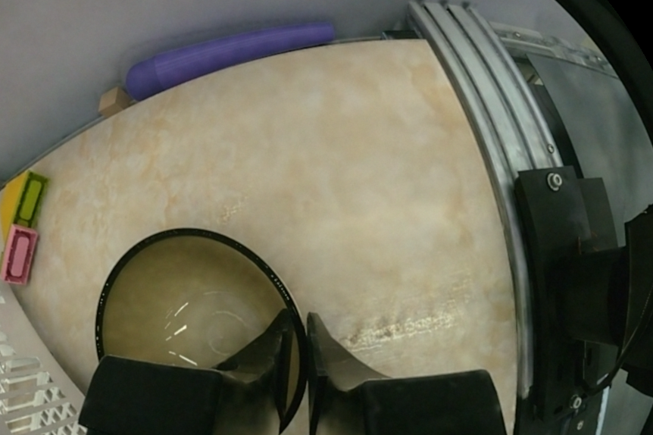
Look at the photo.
<question>How far do the fingertips need to slide left or right to match up with the yellow toy at <7, 208>? Roughly is fine. Tell me briefly.</question>
<answer>Maybe 36 cm left.</answer>
<question>How far do the fingertips need to slide left or right to match up with the pink toy brick? Roughly is fine. Tell me briefly.</question>
<answer>Maybe 31 cm left.</answer>
<question>From where this photo was taken, how far away is the yellow toy at <7, 208>? Roughly is fine. Tell me briefly.</question>
<answer>23 cm from the camera.</answer>
<question>How far forward of the tool tip is the pink toy brick, along the tool axis? Roughly is fine. Tell me briefly.</question>
<answer>Close to 6 cm.</answer>
